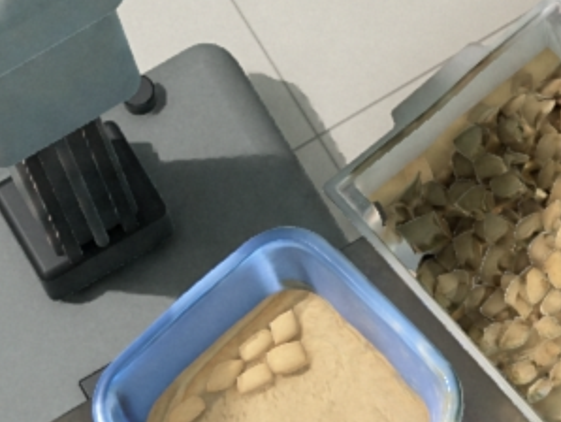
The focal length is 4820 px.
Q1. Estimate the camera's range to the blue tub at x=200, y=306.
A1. 4.49 meters, roughly.

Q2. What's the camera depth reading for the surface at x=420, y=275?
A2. 4.53 meters.

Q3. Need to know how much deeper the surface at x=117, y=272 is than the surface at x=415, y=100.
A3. About 0.77 meters.

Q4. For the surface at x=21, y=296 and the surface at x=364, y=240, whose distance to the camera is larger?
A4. Probably the surface at x=21, y=296.

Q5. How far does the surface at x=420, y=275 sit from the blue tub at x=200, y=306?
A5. Around 0.21 meters, point to point.

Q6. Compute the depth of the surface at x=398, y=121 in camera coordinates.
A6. Its depth is about 4.53 meters.

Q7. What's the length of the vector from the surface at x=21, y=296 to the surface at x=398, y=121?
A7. Around 0.89 meters, point to point.

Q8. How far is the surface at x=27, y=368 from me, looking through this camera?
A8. I'd say 5.28 meters.

